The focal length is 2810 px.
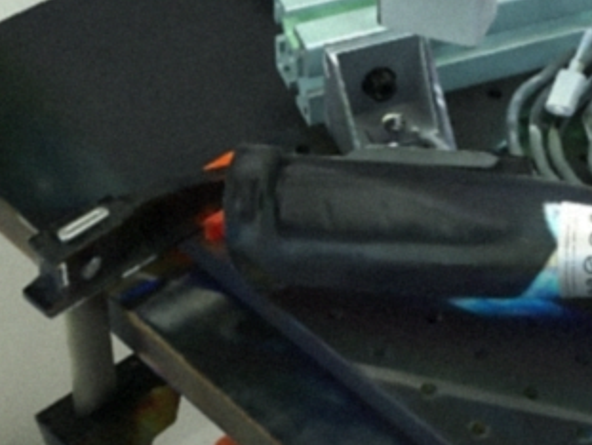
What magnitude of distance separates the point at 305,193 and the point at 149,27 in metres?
0.19

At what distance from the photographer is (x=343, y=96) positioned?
3.470ft

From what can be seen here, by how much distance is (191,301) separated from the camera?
103.6 centimetres

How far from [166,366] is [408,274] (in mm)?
103

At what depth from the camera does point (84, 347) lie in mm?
1039

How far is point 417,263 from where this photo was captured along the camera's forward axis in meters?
0.98

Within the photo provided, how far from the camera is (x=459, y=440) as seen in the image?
3.173ft

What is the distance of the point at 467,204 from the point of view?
0.98 metres

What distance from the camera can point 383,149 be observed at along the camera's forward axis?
101.0 cm

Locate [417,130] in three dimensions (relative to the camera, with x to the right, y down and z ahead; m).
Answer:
(0.046, -0.035, 1.073)

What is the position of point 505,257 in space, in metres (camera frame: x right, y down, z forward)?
(0.072, 0.012, 0.970)

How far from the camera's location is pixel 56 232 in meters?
1.00

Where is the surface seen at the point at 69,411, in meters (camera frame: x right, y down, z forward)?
(-0.086, 0.072, 1.064)

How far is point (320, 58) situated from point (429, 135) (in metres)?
0.05

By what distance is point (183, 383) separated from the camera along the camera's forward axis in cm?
102.2
